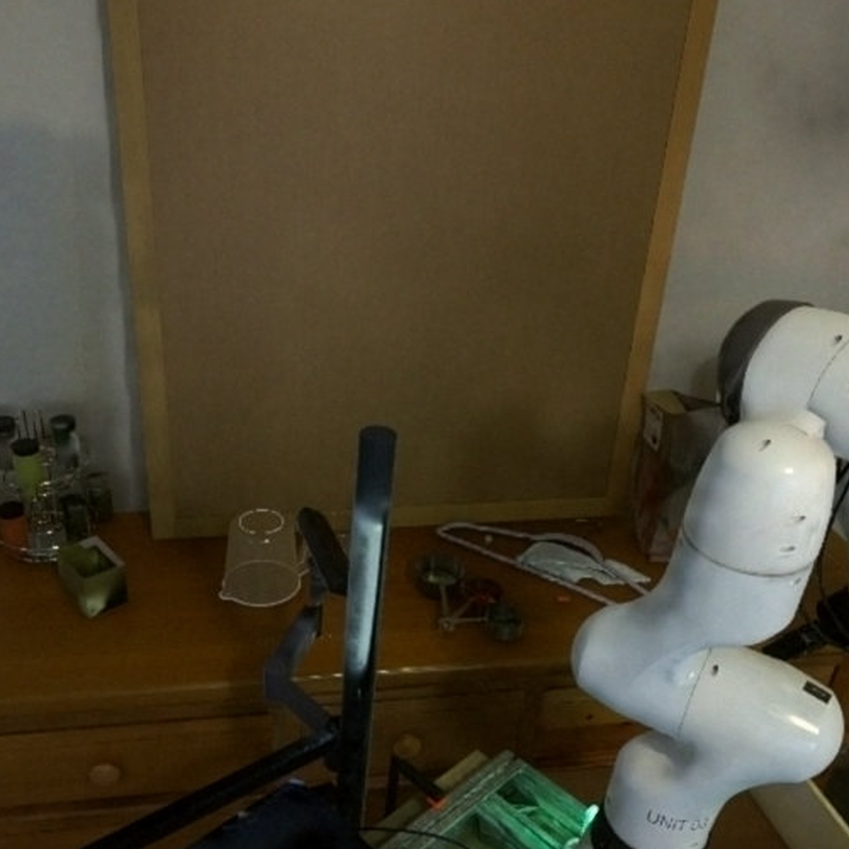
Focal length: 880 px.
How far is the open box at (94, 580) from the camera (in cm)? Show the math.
Real span ≈ 12.6 cm
Edge pixels: (80, 541), (106, 610)
Span in pixels = sqrt((106 - 80)^2 + (610 - 541)^2) = 74 px
Distance from the camera = focal length * real span / span in pixels = 880 * 12.6 / 74 = 149.8 cm
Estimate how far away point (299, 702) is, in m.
1.048
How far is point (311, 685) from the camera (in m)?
1.302
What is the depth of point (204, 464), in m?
1.545
